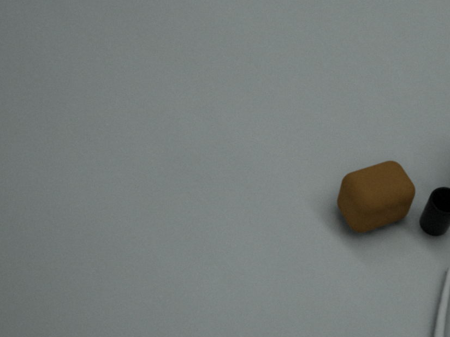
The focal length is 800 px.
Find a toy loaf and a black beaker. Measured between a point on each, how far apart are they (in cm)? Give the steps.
Toy loaf: pixel (357, 196), depth: about 67.7 cm
Black beaker: pixel (434, 218), depth: about 69.6 cm
Difference in the image plane: about 7.0 cm
Depth difference = 69.6 - 67.7 = 1.9 cm
Total distance = sqrt(difference in the image plane^2 + depth difference^2) = sqrt(7.0^2 + 1.9^2) = 7.3 cm
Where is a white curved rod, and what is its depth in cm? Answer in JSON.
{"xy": [438, 334], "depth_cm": 64.6}
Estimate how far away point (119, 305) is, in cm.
62.9
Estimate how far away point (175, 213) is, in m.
0.691
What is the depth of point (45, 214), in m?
0.670
